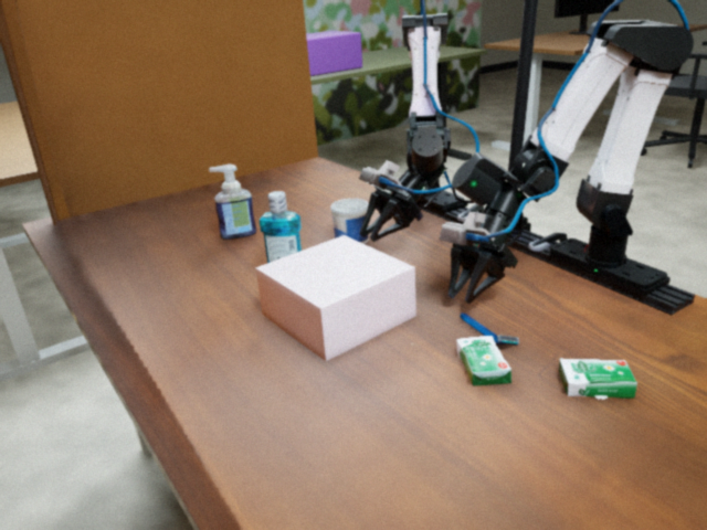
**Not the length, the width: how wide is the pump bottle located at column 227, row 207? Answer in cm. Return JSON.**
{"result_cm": 8}

